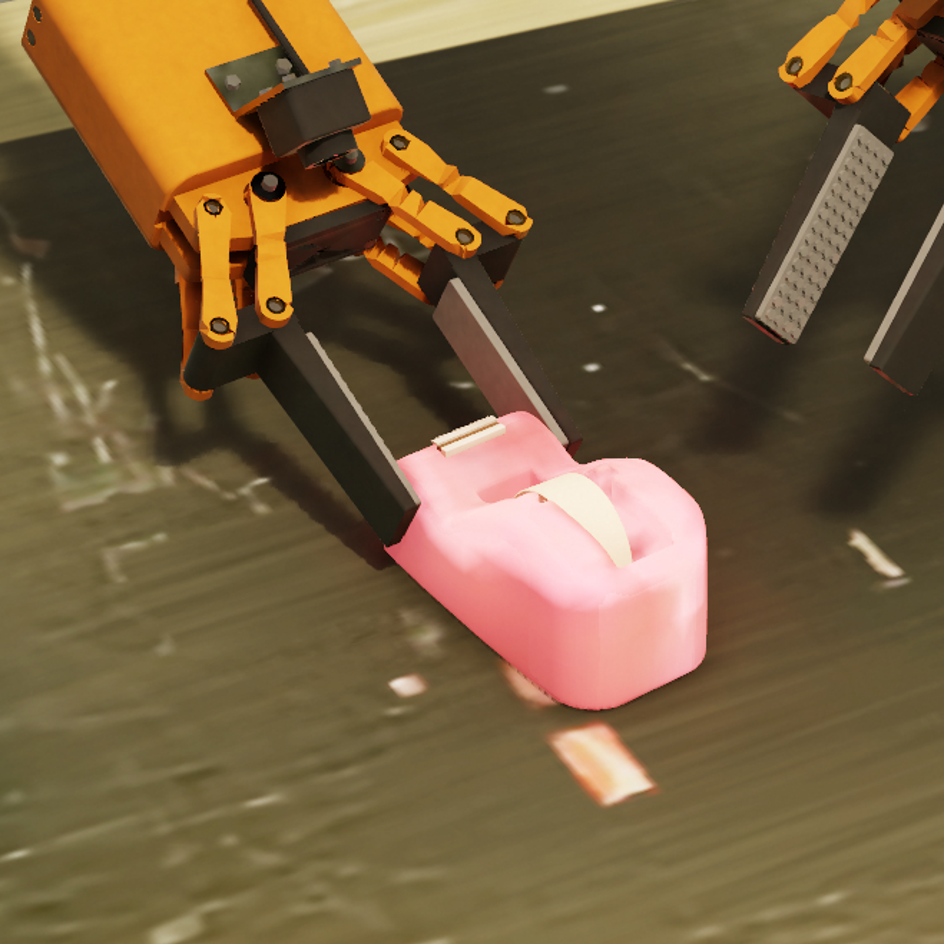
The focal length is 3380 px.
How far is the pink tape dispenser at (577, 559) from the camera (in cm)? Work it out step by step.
True size ≈ 10.1 cm
Endpoints: (433, 439), (700, 662)
Size in pixels = √((700 - 433)² + (662 - 439)²) = 348 px
Depth = focal length × true size / size in pixels = 3380 × 10.1 / 348 = 98.1 cm
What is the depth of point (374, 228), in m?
1.016
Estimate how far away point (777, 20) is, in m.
1.263
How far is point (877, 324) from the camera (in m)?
1.095
